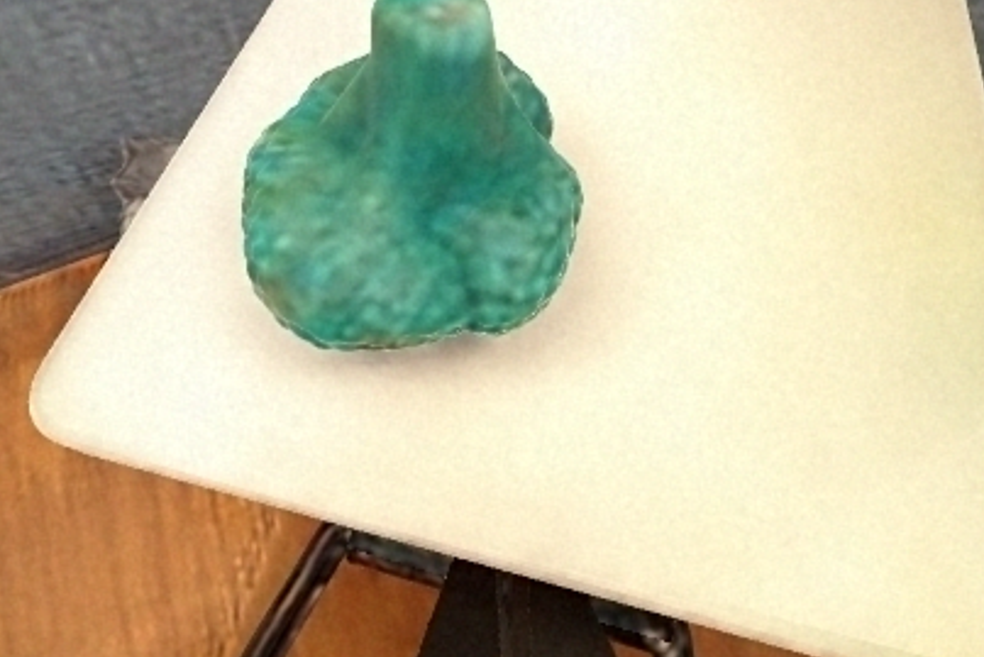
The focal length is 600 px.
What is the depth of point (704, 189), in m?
0.111
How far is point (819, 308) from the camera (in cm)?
9.9
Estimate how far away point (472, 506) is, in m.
0.084
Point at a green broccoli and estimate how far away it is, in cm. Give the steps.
Position in the image: (374, 206)
Endpoints: (244, 187), (549, 143)
Size in pixels = √((549 - 244)² + (187 - 143)²) = 308 px
True size ≈ 4.2 cm
Depth = focal length · true size / size in pixels = 600 · 4.2 / 308 = 8.2 cm
